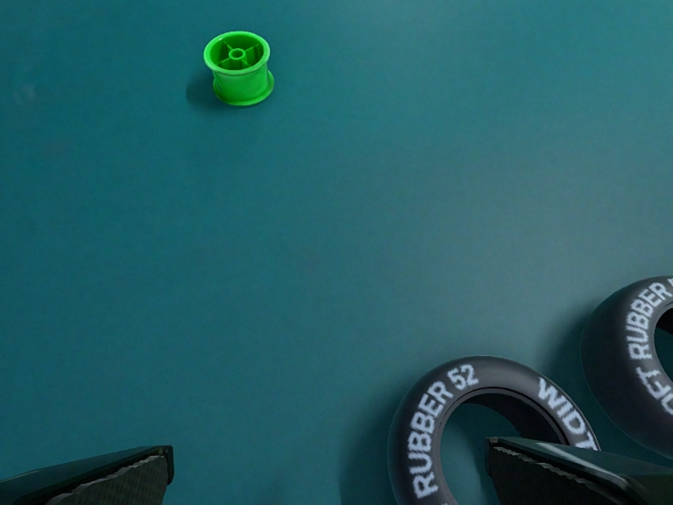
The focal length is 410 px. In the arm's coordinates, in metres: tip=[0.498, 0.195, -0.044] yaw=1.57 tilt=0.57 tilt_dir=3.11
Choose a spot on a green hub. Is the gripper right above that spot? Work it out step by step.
Green hub: at (237, 74)
Going straight down, the gripper lands at: (331, 464)
Error right in the image ≈ -0.037 m
Error up in the image ≈ 0.134 m
Image right, in the arm's axes = (cos(yaw), sin(yaw)) = (cos(1.57), sin(1.57)) = (0.001, 1.000)
Image up, in the arm's axes = (-sin(yaw), cos(yaw)) = (-1.000, 0.001)
Move = error right * image right + error up * image up = -0.037 * (0.001, 1.000) + 0.134 * (-1.000, 0.001) = (-0.134, -0.037) m
Target = tip + move = (0.498, 0.195) + (-0.134, -0.037) = (0.364, 0.158) m
Distance to move = sqrt((-0.134)^2 + (-0.037)^2) = 0.139 m
Lined up (within 0.02 m)? 0.139 >= 0.02, so no
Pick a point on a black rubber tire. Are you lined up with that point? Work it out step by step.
Black rubber tire: at (529, 397)
Going straight down, the gripper lands at: (331, 464)
Error right in the image ≈ 0.048 m
Error up in the image ≈ 0.015 m
Image right, in the arm's axes = (cos(yaw), sin(yaw)) = (cos(1.57), sin(1.57)) = (0.001, 1.000)
Image up, in the arm's axes = (-sin(yaw), cos(yaw)) = (-1.000, 0.001)
Move = error right * image right + error up * image up = 0.048 * (0.001, 1.000) + 0.015 * (-1.000, 0.001) = (-0.015, 0.048) m
Target = tip + move = (0.498, 0.195) + (-0.015, 0.048) = (0.483, 0.243) m
Distance to move = sqrt((-0.015)^2 + 0.048^2) = 0.050 m
Lined up (within 0.02 m)? 0.050 >= 0.02, so no
